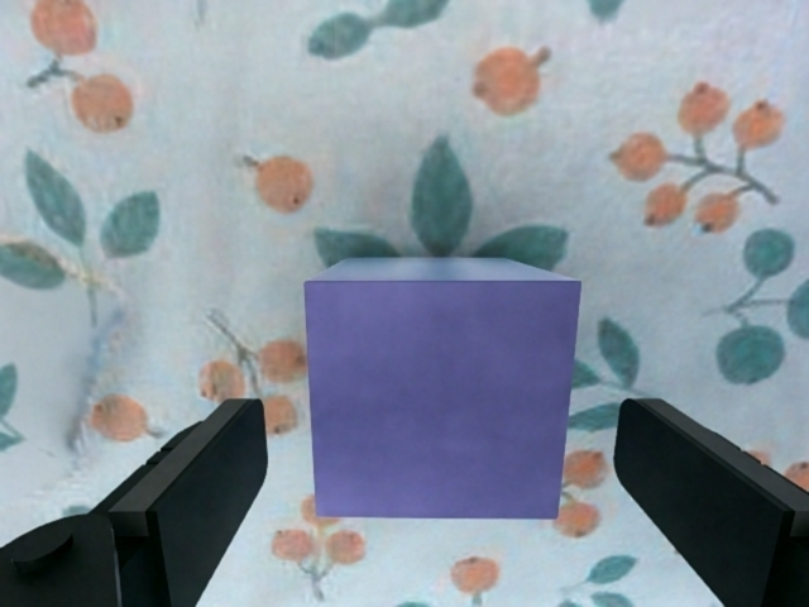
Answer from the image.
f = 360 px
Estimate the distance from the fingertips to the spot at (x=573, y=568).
170 mm
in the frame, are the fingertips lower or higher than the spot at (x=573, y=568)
higher
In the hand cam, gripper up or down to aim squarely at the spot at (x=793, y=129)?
up
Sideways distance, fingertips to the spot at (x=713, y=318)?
right by 133 mm
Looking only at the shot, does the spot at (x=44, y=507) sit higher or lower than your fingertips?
lower
